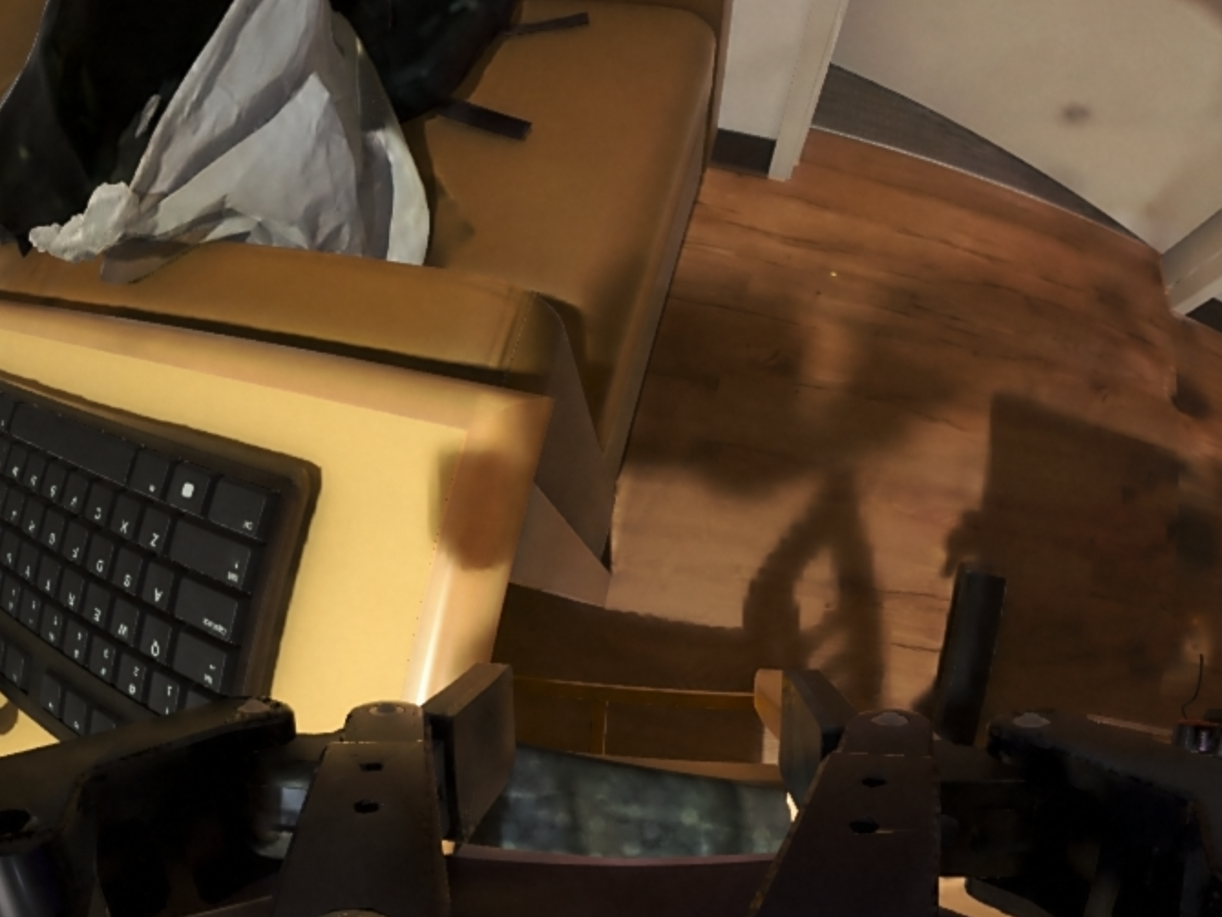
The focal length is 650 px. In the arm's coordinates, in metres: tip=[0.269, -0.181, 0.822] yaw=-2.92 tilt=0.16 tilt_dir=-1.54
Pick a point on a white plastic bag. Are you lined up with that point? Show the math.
White plastic bag: at (247, 152)
Where the gripper would land: (652, 627)
Error right in the image ≈ -0.263 m
Error up in the image ≈ 0.293 m
Image right, in the arm's axes = (cos(yaw), sin(yaw)) = (cos(-2.92), sin(-2.92)) = (-0.976, -0.220)
Image up, in the arm's axes = (-sin(yaw), cos(yaw)) = (0.220, -0.976)
Move = error right · image right + error up · image up = -0.263 · (-0.976, -0.220) + 0.293 · (0.220, -0.976) = (0.321, -0.228) m
Target = tip + move = (0.269, -0.181) + (0.321, -0.228) = (0.590, -0.409) m
Distance to move = √(0.321² + (-0.228)²) = 0.394 m
Lined up (within 0.02 m)? 0.394 ≥ 0.02, so no
